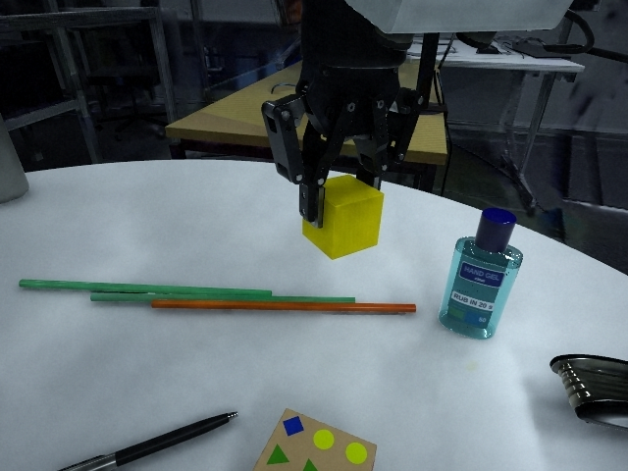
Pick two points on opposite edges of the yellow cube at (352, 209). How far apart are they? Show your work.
Actual size ≈ 6.8 cm
Edge pixels: (324, 254), (368, 185)
Apparent size = √((368 - 324)² + (254 - 185)²) = 82 px
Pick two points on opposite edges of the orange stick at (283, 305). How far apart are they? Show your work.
Actual size ≈ 24.5 cm
Edge pixels: (151, 303), (415, 308)
Apparent size = √((415 - 151)² + (308 - 303)²) = 264 px
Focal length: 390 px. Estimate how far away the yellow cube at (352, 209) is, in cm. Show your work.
Distance = focal length × actual size / apparent size = 390 × 6.8 / 82 = 32.3 cm
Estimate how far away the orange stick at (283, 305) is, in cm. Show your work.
Distance = focal length × actual size / apparent size = 390 × 24.5 / 264 = 36.2 cm
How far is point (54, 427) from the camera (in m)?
0.264
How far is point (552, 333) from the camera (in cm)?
34.4
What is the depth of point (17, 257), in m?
0.429
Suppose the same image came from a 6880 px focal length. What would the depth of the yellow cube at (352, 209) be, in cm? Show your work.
Distance = focal length × actual size / apparent size = 6880 × 6.8 / 82 = 570.5 cm
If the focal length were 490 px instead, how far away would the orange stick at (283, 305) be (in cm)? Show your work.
Distance = focal length × actual size / apparent size = 490 × 24.5 / 264 = 45.5 cm
